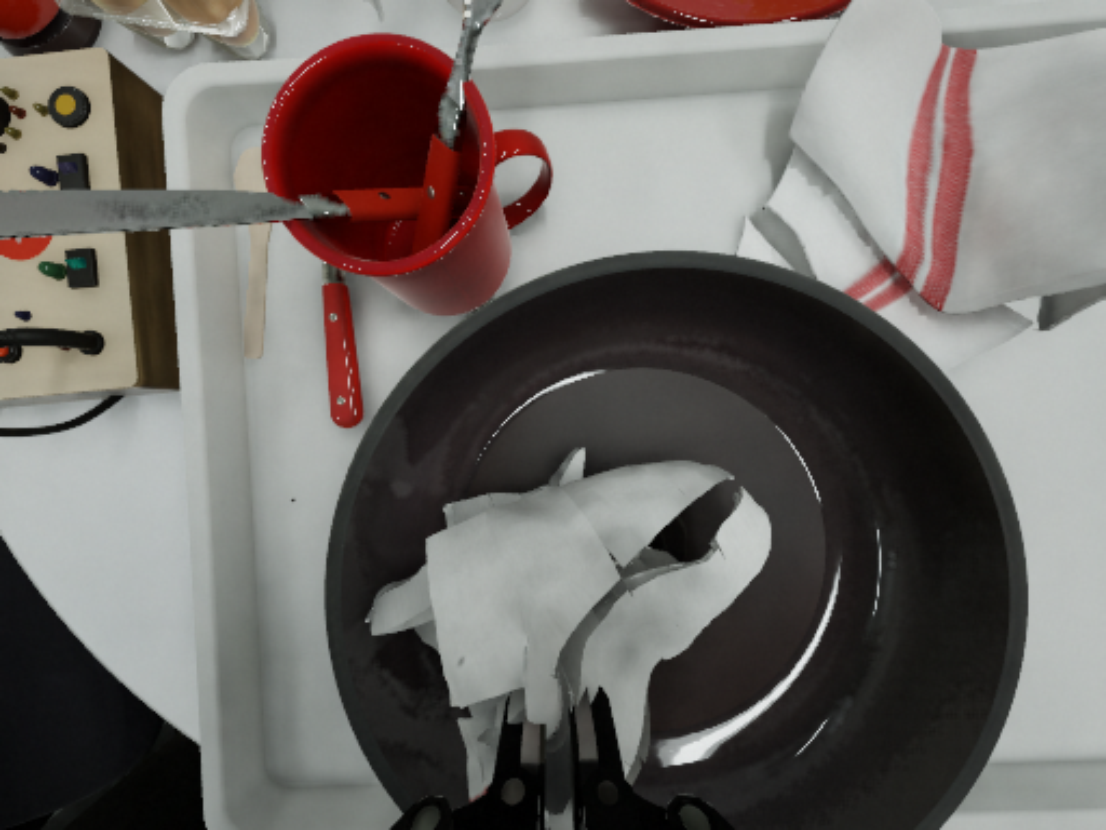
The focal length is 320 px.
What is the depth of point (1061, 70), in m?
0.155
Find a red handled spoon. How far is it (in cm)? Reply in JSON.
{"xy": [346, 392], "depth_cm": 19.4}
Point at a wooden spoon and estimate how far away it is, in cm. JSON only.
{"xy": [260, 238], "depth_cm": 20.4}
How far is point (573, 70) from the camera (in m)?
0.182
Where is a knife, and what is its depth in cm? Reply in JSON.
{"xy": [236, 210], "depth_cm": 11.3}
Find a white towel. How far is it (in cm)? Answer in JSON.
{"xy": [534, 625], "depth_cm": 11.1}
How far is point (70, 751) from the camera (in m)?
0.484
